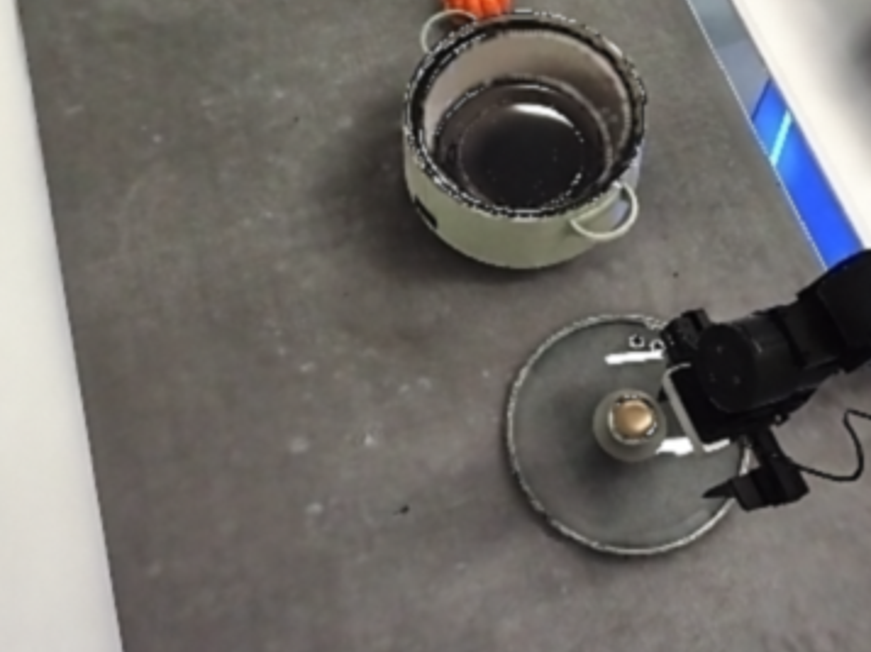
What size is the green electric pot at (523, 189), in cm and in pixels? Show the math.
Real span ≈ 26.5 cm
Opposite edges: (521, 268), (528, 12)
Span in pixels = √((528 − 521)² + (268 − 12)²) = 256 px
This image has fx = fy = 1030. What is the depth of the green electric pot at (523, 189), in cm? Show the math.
Distance = focal length × real span ÷ span in pixels = 1030 × 26.5 ÷ 256 = 106.6 cm
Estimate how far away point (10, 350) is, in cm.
89.5
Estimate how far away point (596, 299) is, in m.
1.075
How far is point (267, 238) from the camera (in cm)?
111.4
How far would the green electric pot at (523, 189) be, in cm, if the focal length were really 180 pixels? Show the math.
Distance = focal length × real span ÷ span in pixels = 180 × 26.5 ÷ 256 = 18.6 cm
